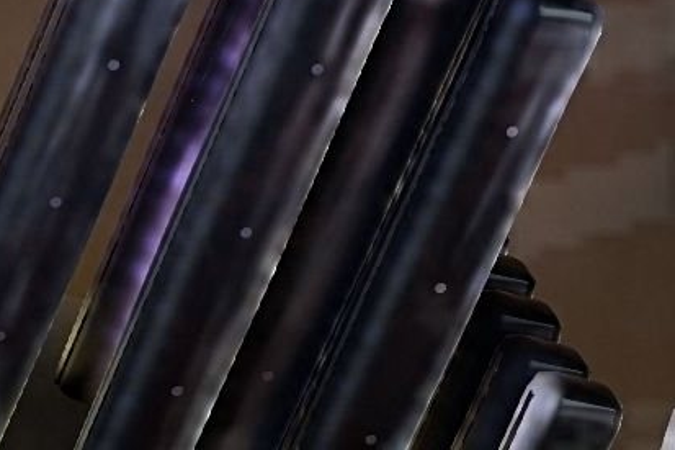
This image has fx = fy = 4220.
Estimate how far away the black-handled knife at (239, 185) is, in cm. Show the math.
True span ~ 1.9 cm
Edges: (193, 166), (300, 212)
Apparent span = sqrt((300 - 193)**2 + (212 - 166)**2) = 116 px
Depth = focal length * true span / apparent span = 4220 * 1.9 / 116 = 69.1 cm
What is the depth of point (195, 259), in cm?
69.3
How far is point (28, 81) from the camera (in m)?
0.70
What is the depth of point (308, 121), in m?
0.69
